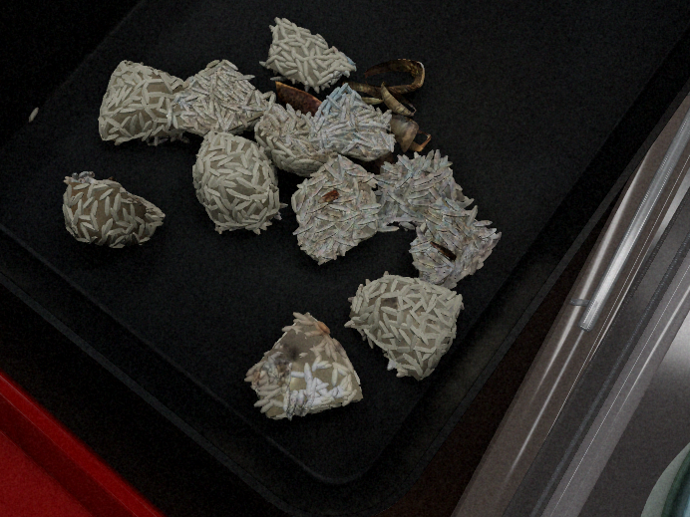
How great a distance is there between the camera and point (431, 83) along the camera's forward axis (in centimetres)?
25.9

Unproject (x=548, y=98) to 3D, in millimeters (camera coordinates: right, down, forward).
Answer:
(71, -56, 257)

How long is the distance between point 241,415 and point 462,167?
11.0 centimetres

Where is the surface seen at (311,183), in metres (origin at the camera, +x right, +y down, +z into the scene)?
(-0.010, -0.023, 0.227)

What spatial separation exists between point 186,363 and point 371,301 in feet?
0.203

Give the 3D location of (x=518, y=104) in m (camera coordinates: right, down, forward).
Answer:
(0.060, -0.053, 0.256)

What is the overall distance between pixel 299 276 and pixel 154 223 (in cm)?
5.0

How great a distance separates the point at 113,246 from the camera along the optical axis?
0.230 metres

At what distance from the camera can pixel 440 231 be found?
0.230m

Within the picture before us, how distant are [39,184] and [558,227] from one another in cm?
17.2

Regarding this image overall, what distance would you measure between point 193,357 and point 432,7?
0.494ft

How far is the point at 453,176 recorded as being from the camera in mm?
248

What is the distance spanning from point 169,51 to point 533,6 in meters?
0.133

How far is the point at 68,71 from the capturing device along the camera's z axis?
260 mm

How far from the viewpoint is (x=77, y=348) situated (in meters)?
0.235

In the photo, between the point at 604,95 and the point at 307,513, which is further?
the point at 604,95

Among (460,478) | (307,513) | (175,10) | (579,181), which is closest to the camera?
(307,513)

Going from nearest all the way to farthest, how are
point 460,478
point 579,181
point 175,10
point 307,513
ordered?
point 307,513
point 460,478
point 579,181
point 175,10

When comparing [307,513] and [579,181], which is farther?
[579,181]

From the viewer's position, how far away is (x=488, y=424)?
0.228 metres

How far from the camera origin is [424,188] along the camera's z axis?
239 mm

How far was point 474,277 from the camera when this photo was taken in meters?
0.238

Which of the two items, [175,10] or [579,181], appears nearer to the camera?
[579,181]
